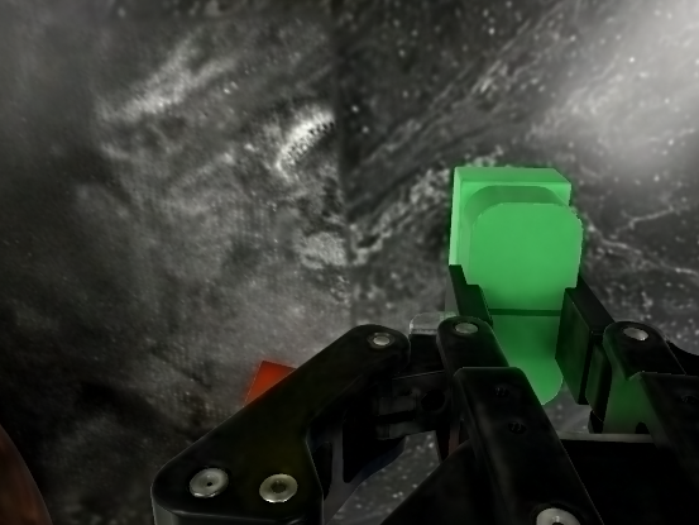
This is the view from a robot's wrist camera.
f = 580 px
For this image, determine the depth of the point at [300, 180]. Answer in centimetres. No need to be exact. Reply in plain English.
Estimated at 22 cm.
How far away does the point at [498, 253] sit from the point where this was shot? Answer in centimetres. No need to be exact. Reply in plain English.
Estimated at 15 cm.
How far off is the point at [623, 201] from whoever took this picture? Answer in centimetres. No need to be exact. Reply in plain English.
Maybe 21 cm.
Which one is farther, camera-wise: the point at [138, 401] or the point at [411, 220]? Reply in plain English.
Probably the point at [138, 401].
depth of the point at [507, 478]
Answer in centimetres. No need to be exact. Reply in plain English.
I'd say 8 cm.
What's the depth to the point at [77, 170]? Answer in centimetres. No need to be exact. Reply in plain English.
That's 22 cm.
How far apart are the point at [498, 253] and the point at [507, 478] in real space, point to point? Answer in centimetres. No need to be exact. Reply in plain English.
Roughly 8 cm in a straight line.
